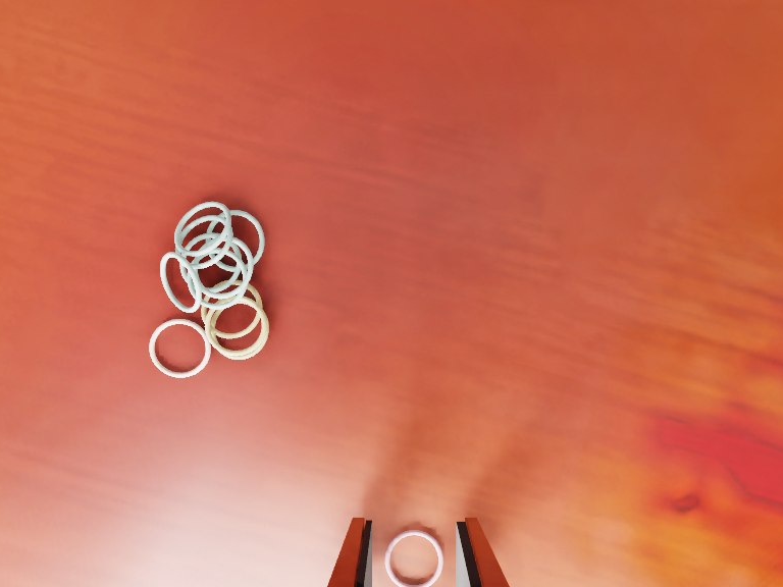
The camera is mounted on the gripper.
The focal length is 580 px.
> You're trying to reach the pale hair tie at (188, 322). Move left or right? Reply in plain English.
Relative to my fingers, the pale hair tie at (188, 322) is on my left.
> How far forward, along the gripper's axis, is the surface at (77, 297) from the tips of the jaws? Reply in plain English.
The surface at (77, 297) lies ahead of the gripper tips, along the gripper axis, by 0.8 centimetres.
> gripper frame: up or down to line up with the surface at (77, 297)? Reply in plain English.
For pointing at the surface at (77, 297), the required vertical shift in the tool frame is up.
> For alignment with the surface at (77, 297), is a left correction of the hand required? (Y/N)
Y.
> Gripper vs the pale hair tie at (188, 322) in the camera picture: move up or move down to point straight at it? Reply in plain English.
To point right at the pale hair tie at (188, 322), the image-frame shift for the gripper is up.
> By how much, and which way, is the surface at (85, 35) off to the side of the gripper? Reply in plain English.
The lateral offset of the surface at (85, 35) from the gripper fingertips is 11.2 centimetres left.
